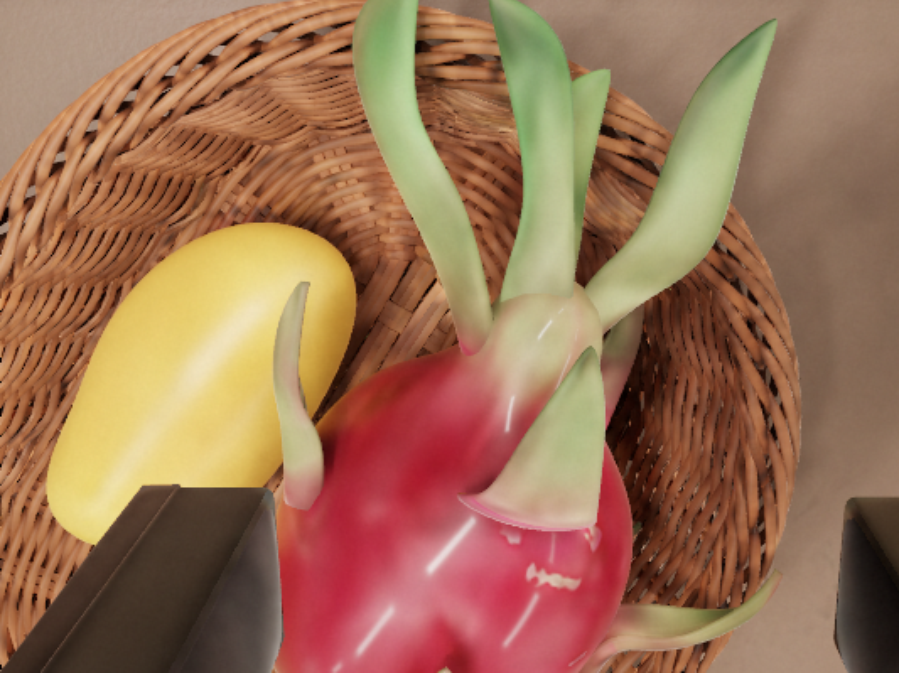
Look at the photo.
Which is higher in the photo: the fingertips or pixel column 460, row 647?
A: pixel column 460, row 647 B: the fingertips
B: the fingertips
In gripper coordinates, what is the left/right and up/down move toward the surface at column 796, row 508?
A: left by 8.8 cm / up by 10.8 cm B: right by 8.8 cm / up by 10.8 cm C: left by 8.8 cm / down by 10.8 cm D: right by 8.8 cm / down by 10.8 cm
D: right by 8.8 cm / down by 10.8 cm
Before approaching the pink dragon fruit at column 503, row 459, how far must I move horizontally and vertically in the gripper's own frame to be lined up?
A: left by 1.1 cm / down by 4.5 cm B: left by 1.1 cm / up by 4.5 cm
A: left by 1.1 cm / down by 4.5 cm
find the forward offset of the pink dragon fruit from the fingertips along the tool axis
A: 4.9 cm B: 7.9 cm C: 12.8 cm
C: 12.8 cm
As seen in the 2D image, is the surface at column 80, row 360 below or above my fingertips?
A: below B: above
B: above
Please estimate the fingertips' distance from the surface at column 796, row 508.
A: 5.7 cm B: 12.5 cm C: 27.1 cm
C: 27.1 cm
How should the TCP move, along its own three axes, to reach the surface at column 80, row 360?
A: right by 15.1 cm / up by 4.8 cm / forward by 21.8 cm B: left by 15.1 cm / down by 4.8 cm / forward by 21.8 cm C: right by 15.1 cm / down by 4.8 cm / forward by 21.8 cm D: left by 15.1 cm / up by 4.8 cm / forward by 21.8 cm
B: left by 15.1 cm / down by 4.8 cm / forward by 21.8 cm
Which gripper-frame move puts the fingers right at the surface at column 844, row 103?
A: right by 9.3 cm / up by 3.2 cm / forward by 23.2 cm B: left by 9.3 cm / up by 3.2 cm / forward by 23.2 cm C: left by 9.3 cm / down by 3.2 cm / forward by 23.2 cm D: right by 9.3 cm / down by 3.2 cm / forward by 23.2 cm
A: right by 9.3 cm / up by 3.2 cm / forward by 23.2 cm
